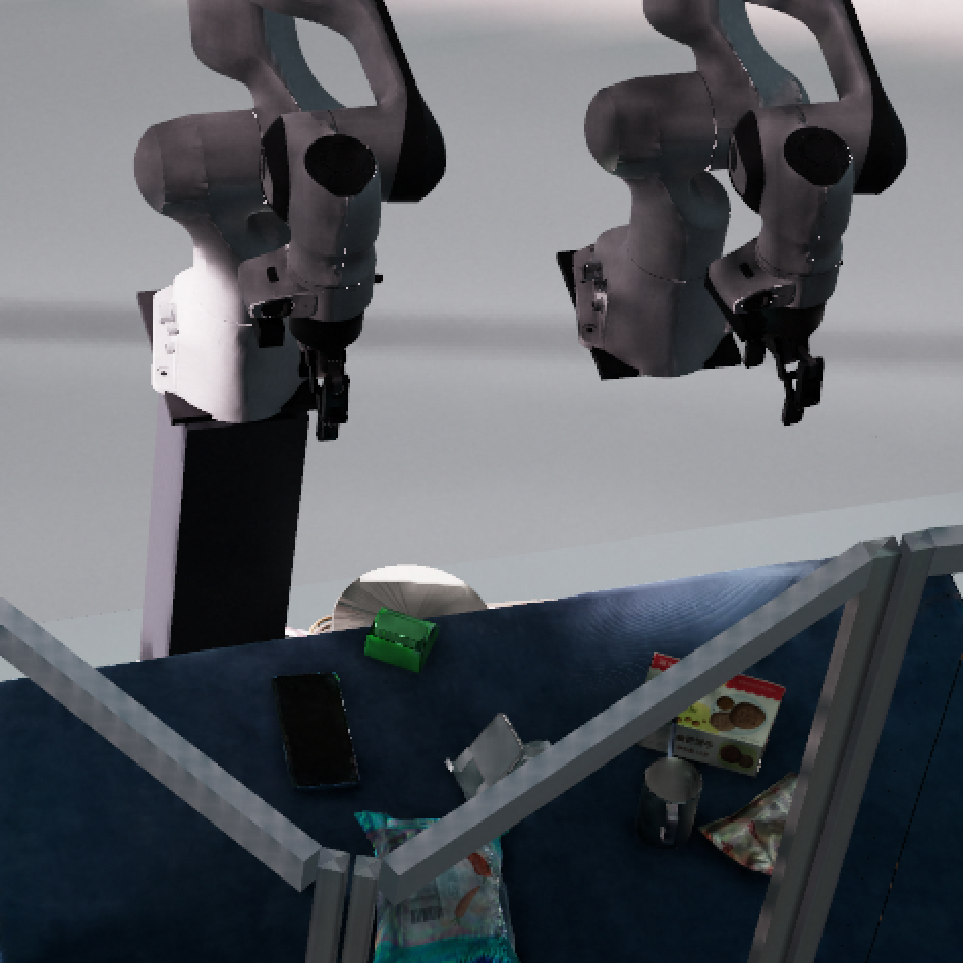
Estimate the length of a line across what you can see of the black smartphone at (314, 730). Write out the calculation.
True size: about 7.7 cm
Edge pixels: (280, 738), (347, 724)
Size in the image = sqrt((347 - 280)^2 + (738 - 724)^2) = 68 px
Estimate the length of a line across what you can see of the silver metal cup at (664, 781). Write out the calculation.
True size: about 6.5 cm
Edge pixels: (643, 778), (702, 789)
Size in the image = sqrt((702 - 643)^2 + (789 - 778)^2) = 60 px
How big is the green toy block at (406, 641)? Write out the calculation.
True size: about 7.2 cm
Edge pixels: (368, 629), (429, 649)
Size in the image = sqrt((429 - 368)^2 + (649 - 629)^2) = 64 px
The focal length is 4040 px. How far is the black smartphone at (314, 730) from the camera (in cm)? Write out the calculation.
Depth = focal length * true size / size in the image = 4040 * 7.7 / 68 = 457.5 cm
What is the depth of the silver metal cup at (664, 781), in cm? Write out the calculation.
Depth = focal length * true size / size in the image = 4040 * 6.5 / 60 = 437.7 cm
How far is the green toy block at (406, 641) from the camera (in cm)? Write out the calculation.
Depth = focal length * true size / size in the image = 4040 * 7.2 / 64 = 454.5 cm
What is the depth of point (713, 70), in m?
4.416
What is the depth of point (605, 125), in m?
4.384
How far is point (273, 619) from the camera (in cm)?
477.6
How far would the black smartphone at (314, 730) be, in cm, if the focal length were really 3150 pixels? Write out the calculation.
Depth = focal length * true size / size in the image = 3150 * 7.7 / 68 = 356.7 cm
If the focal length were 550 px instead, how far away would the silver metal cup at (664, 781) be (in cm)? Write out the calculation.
Depth = focal length * true size / size in the image = 550 * 6.5 / 60 = 59.6 cm
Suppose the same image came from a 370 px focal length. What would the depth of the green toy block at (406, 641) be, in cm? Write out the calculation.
Depth = focal length * true size / size in the image = 370 * 7.2 / 64 = 41.6 cm
